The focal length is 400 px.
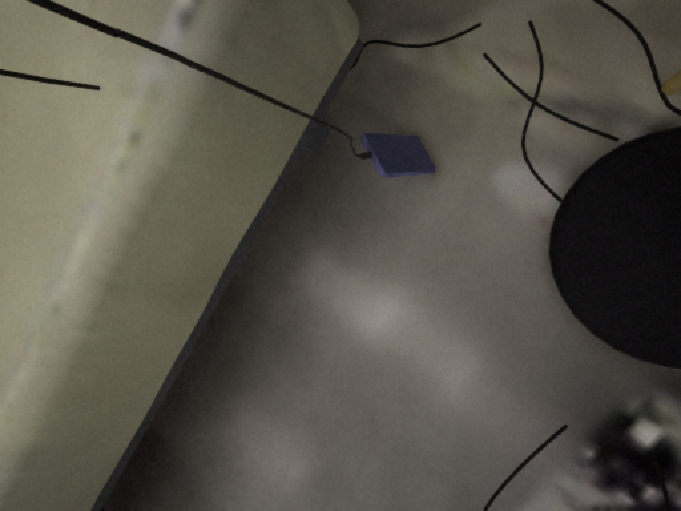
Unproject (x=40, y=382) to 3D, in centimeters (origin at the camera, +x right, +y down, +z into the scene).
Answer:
(-34.4, 14.6, 45.6)

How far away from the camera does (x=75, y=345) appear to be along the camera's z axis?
0.454 metres

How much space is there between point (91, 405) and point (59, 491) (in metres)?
0.190

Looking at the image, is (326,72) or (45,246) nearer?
(45,246)

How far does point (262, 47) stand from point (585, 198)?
1.688 ft

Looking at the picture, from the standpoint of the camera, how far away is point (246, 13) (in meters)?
0.376

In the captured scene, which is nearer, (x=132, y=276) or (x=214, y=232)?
(x=132, y=276)

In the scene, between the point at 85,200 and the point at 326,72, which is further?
the point at 326,72

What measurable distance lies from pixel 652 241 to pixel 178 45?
0.650m

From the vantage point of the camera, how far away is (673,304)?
56.1cm

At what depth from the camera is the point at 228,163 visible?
1.557ft

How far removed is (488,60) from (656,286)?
0.456 meters

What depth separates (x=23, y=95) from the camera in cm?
43.5

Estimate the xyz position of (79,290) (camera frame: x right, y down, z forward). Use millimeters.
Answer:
(-281, 38, 426)

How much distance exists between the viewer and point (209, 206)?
1.632 ft

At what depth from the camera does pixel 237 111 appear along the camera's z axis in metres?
0.439

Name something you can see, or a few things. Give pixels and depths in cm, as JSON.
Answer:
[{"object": "smartphone cable", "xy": [104, 27], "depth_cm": 20.0}]

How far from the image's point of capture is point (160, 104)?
374mm
